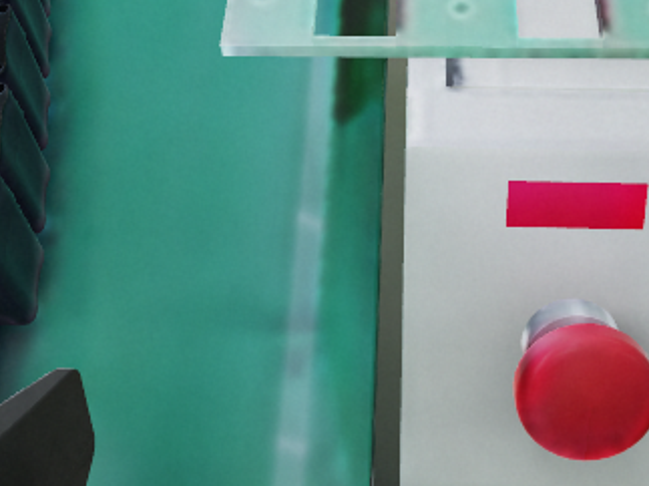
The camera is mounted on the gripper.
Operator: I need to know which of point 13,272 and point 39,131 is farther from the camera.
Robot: Point 39,131 is deeper.
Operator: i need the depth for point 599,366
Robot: 23.0 cm.
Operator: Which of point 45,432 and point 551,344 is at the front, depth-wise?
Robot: Should be point 45,432.
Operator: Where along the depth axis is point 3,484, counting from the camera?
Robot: Looks like 9.9 cm.
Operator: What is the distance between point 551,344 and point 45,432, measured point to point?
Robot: 15.5 cm or so.
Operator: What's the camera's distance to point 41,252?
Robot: Estimated at 40.6 cm.
